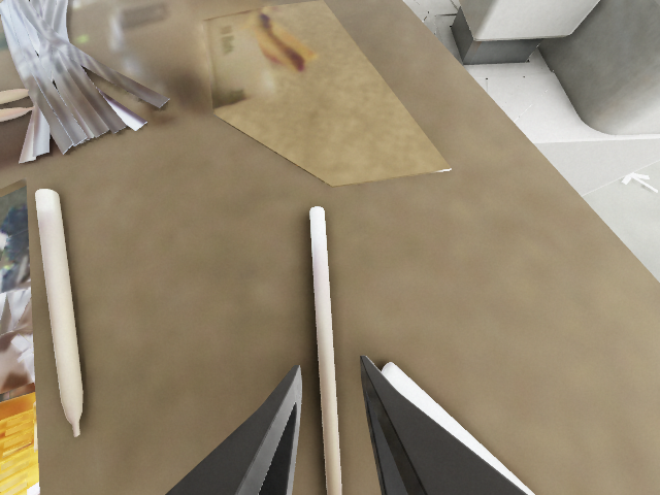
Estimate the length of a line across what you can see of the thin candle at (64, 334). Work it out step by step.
Actual size ≈ 19.4 cm
Opposite edges: (46, 188), (77, 436)
Apparent size = √((77 - 46)² + (436 - 188)²) = 250 px
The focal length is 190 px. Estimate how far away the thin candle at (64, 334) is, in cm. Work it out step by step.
Depth = focal length × actual size / apparent size = 190 × 19.4 / 250 = 14.7 cm
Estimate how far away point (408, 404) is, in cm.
5.7
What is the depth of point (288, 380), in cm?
8.2
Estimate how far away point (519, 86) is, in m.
0.34
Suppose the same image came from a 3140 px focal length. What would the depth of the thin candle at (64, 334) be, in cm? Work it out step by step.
Depth = focal length × actual size / apparent size = 3140 × 19.4 / 250 = 243.7 cm
